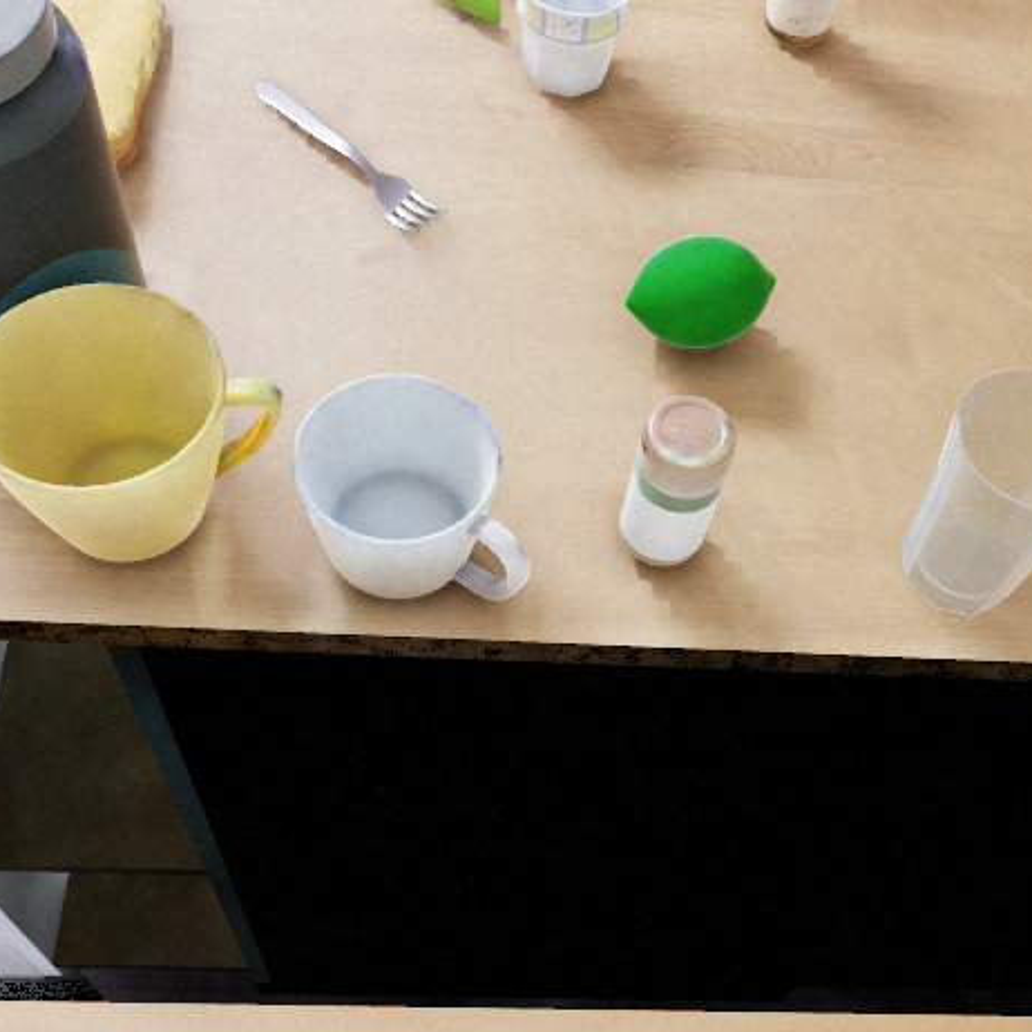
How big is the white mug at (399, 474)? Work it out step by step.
Physical size ≈ 11.9 cm
Edge pixels: (375, 375), (428, 591)
Apparent size = √((428 − 375)² + (591 − 375)²) = 222 px
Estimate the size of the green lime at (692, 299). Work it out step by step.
Physical size ≈ 7.6 cm
Edge pixels: (655, 337), (745, 247)
Apparent size = √((745 − 655)² + (337 − 247)²) = 127 px
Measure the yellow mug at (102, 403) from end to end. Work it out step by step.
Physical size ≈ 13.2 cm
Edge pixels: (2, 316), (207, 495)
Apparent size = √((207 − 2)² + (495 − 316)²) = 272 px
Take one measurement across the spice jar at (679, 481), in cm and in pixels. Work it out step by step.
Physical size ≈ 4.6 cm
Edge pixels: (634, 466), (718, 495)
Apparent size = √((718 − 634)² + (495 − 466)²) = 89 px
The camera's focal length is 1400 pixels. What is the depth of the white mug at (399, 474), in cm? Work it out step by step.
Distance from the camera = focal length × physical size / apparent size = 1400 × 11.9 / 222 = 75.0 cm
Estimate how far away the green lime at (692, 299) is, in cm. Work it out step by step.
Distance from the camera = focal length × physical size / apparent size = 1400 × 7.6 / 127 = 83.8 cm
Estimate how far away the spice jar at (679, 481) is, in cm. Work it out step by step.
Distance from the camera = focal length × physical size / apparent size = 1400 × 4.6 / 89 = 72.4 cm
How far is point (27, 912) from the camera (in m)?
1.330
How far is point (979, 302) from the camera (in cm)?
92.2
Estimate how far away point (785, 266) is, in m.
0.919
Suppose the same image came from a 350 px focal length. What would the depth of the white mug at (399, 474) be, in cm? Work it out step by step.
Distance from the camera = focal length × physical size / apparent size = 350 × 11.9 / 222 = 18.8 cm
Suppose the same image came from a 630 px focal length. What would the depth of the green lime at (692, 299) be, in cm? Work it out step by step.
Distance from the camera = focal length × physical size / apparent size = 630 × 7.6 / 127 = 37.7 cm
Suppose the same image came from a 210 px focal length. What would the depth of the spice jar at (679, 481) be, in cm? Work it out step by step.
Distance from the camera = focal length × physical size / apparent size = 210 × 4.6 / 89 = 10.9 cm
